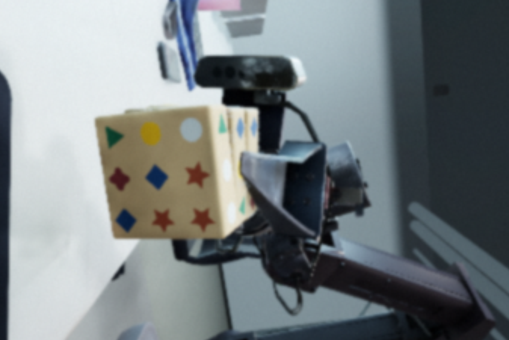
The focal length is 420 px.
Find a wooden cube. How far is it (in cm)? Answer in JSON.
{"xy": [157, 156], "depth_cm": 18.1}
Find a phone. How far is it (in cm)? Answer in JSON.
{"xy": [169, 64], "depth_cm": 89.5}
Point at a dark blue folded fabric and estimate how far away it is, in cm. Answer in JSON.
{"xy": [183, 14], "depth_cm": 113.4}
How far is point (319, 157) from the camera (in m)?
0.261
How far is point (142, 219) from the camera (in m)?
0.189
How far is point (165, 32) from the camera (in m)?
0.930
